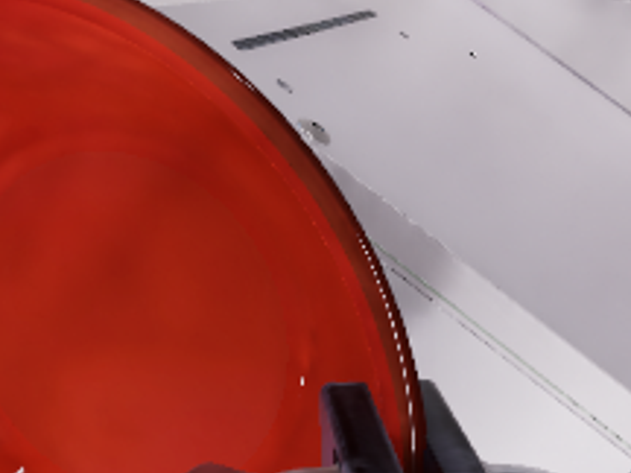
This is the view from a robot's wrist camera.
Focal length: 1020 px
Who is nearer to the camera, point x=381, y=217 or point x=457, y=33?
point x=381, y=217

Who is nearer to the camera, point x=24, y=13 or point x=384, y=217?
point x=24, y=13

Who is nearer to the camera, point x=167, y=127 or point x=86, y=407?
point x=167, y=127

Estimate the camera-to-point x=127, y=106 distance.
roughly 198 mm

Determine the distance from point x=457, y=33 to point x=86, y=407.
roughly 289 mm

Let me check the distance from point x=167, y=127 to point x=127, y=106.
roughly 9 mm

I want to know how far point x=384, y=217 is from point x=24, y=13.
roughly 93 mm

